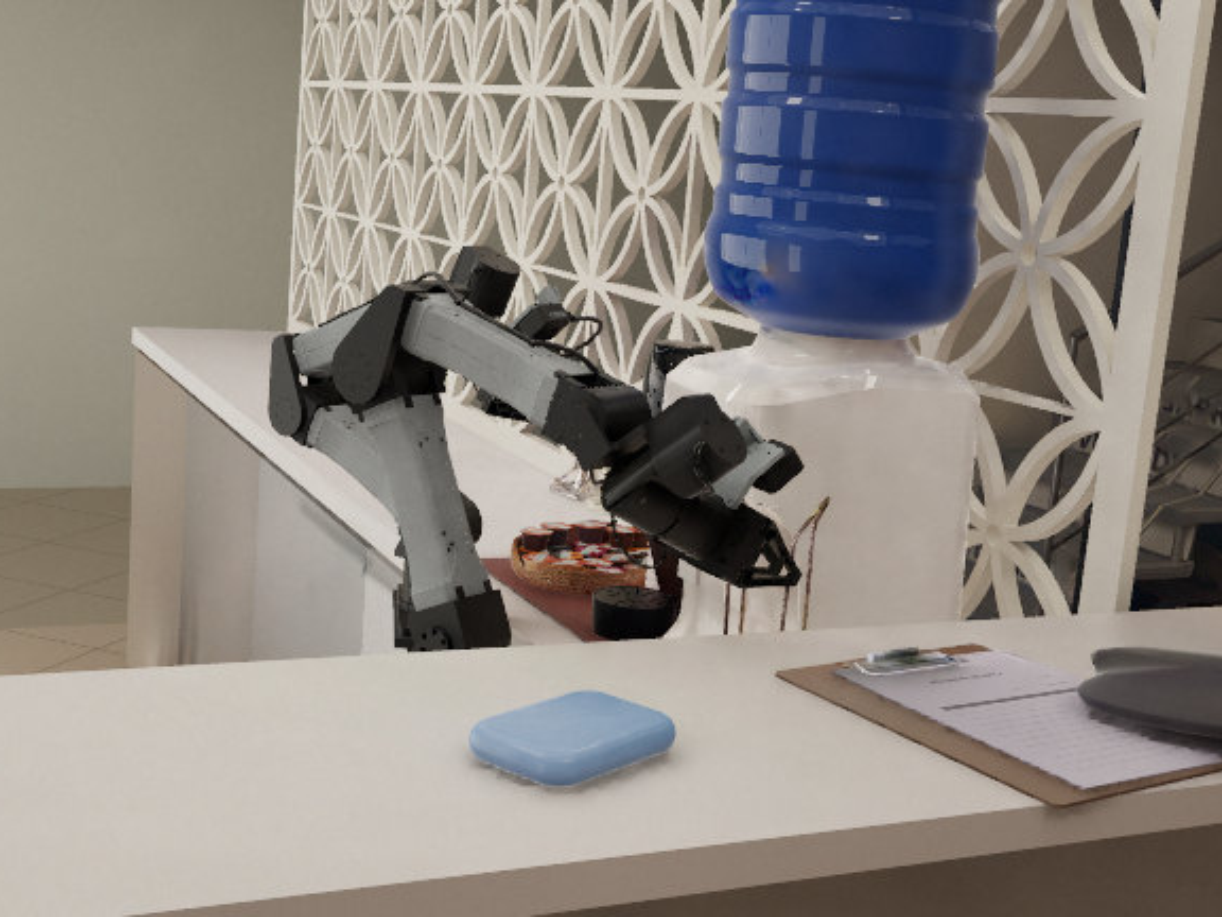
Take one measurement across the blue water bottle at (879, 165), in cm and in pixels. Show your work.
Actual size ≈ 27.4 cm
Opposite edges: (717, 151), (983, 174)
Size in pixels = √((983 − 717)² + (174 − 151)²) = 267 px
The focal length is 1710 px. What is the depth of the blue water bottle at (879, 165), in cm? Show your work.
Distance = focal length × actual size / size in pixels = 1710 × 27.4 / 267 = 175.5 cm
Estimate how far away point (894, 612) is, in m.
1.784
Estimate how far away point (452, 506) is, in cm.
159.5
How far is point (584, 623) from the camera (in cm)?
213.8
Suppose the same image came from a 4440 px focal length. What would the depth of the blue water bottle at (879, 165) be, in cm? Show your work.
Distance = focal length × actual size / size in pixels = 4440 × 27.4 / 267 = 455.6 cm
